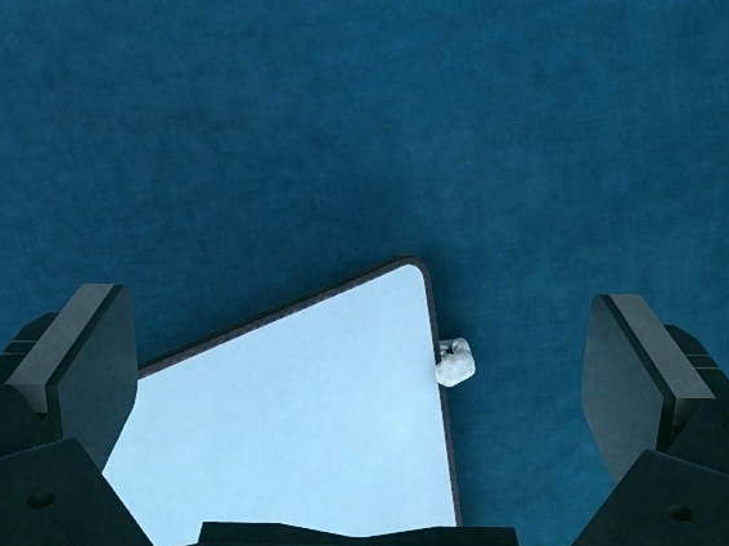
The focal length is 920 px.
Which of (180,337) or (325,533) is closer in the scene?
(325,533)

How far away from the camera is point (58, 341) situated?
0.126 m

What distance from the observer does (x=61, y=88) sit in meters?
0.425

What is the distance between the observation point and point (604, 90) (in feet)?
1.370

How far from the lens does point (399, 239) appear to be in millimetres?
447

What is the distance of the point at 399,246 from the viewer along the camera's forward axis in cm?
44.8

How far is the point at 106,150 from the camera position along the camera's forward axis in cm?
43.5

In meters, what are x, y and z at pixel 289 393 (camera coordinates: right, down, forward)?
(-0.031, 0.050, 0.382)

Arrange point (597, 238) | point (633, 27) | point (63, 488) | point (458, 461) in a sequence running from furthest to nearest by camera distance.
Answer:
point (458, 461) > point (597, 238) > point (633, 27) > point (63, 488)

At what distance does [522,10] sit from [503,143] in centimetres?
6.0

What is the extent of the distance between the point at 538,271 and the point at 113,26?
230 mm

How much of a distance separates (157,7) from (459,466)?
278 mm

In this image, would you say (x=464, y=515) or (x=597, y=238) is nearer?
(x=597, y=238)

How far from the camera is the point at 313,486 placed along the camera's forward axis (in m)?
0.400

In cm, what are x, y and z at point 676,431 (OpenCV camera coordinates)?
(3.9, 2.0, 11.5)

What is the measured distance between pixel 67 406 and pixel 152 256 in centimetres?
34.3

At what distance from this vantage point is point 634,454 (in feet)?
0.413
